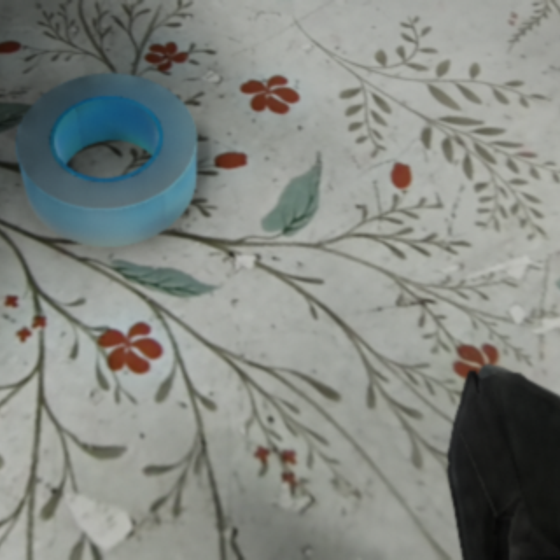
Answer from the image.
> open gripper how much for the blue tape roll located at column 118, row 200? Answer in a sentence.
That'd be about 0.047 m.
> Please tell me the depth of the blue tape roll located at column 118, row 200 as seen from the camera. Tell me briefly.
Depth: 0.221 m.
